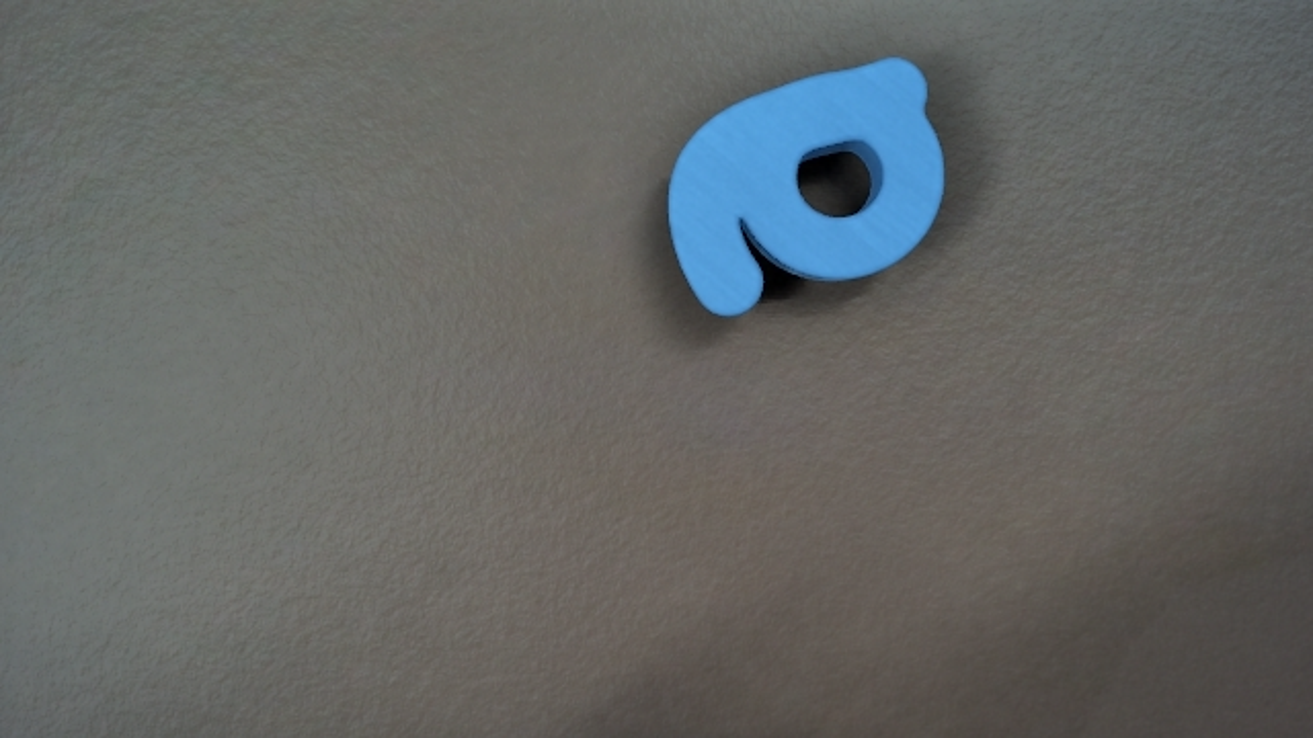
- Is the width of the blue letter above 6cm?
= no
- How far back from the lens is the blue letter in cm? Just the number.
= 14.9
